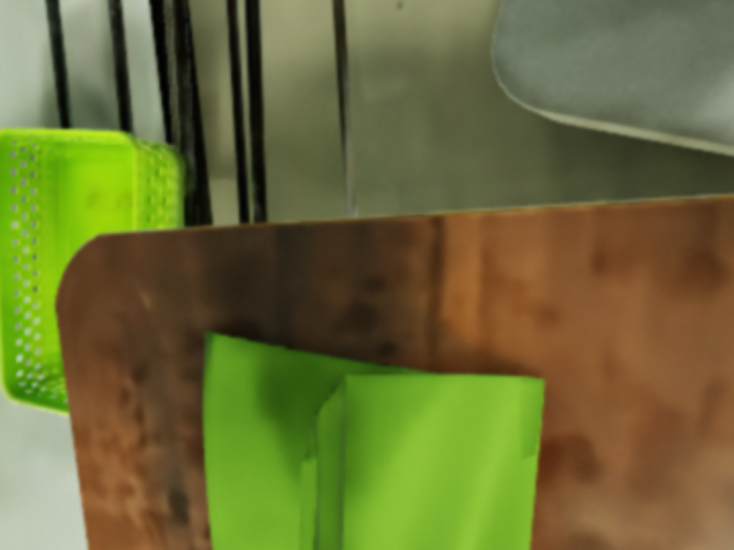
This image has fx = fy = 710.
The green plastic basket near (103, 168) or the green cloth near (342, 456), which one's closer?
The green cloth.
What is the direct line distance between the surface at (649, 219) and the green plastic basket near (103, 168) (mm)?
About 596 mm.
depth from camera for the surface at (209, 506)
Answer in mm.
About 276 mm.
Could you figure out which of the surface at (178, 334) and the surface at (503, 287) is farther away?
The surface at (178, 334).
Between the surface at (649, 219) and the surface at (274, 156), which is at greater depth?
The surface at (274, 156).
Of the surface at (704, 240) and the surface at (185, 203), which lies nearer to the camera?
The surface at (704, 240).
